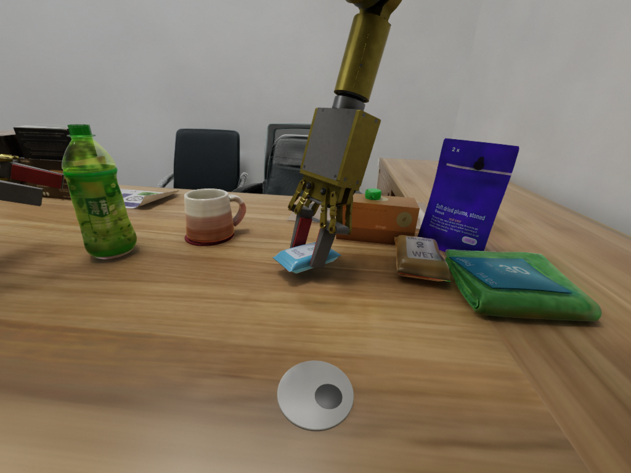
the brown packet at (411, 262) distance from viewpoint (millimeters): 427
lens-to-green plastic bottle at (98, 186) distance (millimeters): 410
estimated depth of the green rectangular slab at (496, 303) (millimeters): 350
